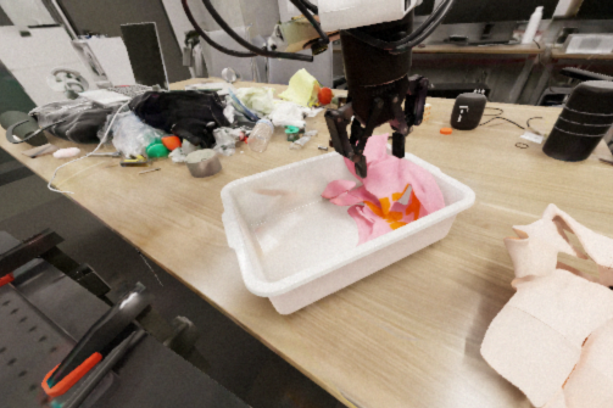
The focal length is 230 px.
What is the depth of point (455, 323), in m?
0.307
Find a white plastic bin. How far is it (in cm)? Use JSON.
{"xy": [310, 263], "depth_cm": 39.2}
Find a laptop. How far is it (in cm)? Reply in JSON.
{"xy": [144, 52], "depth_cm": 95.9}
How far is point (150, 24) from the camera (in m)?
0.859
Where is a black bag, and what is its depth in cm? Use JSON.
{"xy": [62, 124], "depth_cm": 87.2}
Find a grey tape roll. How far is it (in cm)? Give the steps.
Position in the image: (206, 162)
Edges: (189, 169), (217, 157)
Size in the image = √((217 − 189)² + (169 − 157)²) = 30 px
Actual size ≈ 7.9 cm
Depth = focal length × actual size / size in the image = 230 × 7.9 / 30 = 60.6 cm
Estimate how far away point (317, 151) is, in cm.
72.6
